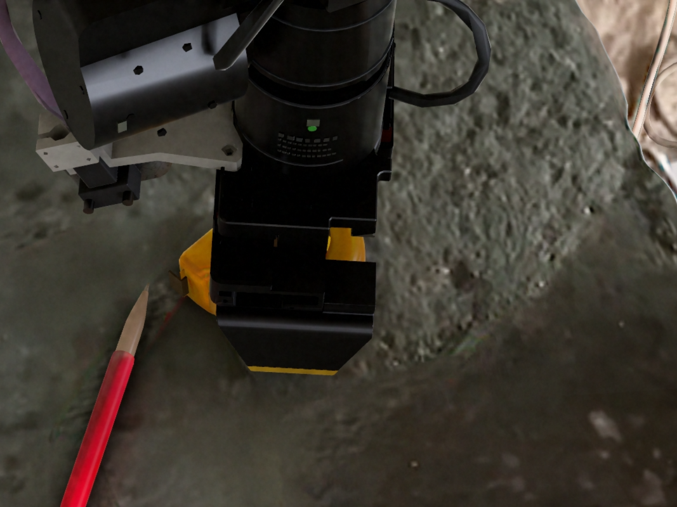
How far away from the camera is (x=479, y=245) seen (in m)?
1.057

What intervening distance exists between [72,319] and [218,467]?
0.319 ft

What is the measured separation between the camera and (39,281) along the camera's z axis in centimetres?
105.0

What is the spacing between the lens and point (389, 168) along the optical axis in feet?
3.045

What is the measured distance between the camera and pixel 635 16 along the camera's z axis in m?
2.107

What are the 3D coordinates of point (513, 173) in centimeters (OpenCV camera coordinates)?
(7.7, -3.5, 107.8)

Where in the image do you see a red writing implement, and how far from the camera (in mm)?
(132, 329), 1024 mm

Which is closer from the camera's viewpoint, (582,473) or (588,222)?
(582,473)

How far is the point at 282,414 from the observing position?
3.317ft

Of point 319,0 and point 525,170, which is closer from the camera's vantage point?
point 319,0

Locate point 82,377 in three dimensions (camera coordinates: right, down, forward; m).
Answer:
(-0.107, 0.052, 1.022)

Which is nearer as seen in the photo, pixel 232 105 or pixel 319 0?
pixel 319 0

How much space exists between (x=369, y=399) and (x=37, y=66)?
0.211 m

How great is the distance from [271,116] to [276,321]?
3.29 inches

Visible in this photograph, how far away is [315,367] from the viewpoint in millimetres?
958

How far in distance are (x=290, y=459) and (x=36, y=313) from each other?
131 mm

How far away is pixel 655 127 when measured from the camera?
204.8cm

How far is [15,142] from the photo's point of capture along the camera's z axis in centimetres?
109.2
